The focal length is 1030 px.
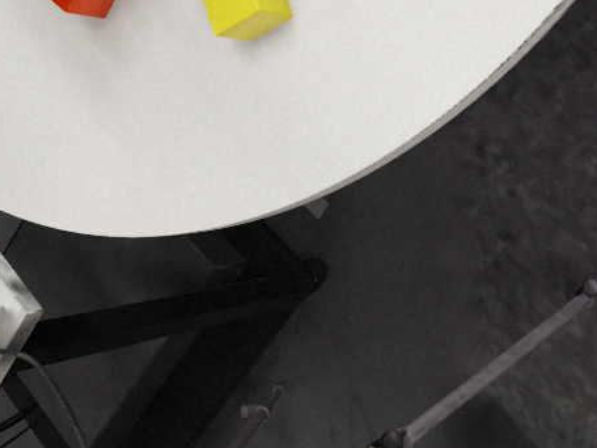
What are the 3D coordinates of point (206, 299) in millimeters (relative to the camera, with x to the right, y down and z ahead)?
(-126, 102, 1423)

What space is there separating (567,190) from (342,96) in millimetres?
744

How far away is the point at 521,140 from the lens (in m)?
1.497

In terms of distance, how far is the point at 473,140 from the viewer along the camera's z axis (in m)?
1.539

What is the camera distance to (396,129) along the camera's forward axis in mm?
785

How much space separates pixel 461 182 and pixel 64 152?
0.739 m

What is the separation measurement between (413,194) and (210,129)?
29.99 inches

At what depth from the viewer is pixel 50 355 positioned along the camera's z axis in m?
1.189

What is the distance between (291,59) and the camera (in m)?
0.834

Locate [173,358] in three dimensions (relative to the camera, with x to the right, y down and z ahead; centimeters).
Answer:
(-20.4, 21.9, 171.1)

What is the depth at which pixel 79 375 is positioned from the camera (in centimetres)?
174.7

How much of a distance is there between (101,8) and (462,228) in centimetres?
78.8

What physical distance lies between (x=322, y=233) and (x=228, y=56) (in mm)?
852

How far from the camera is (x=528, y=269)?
150.6 cm

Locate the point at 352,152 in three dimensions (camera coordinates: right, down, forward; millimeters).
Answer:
(43, -56, 808)

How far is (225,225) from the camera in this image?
886mm

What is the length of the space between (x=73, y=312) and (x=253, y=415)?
1.224 feet

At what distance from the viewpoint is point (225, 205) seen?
0.882m
